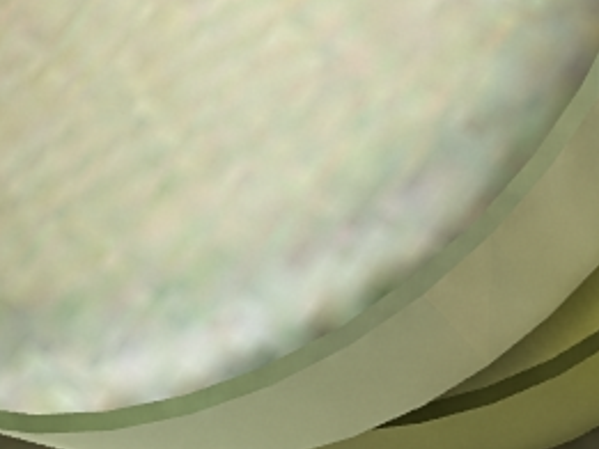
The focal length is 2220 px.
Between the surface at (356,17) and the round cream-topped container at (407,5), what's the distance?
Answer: 3 mm
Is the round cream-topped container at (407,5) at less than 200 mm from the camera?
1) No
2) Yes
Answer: 2
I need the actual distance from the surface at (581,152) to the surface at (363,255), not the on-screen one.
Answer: 15 mm
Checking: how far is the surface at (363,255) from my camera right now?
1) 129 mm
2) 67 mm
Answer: 1
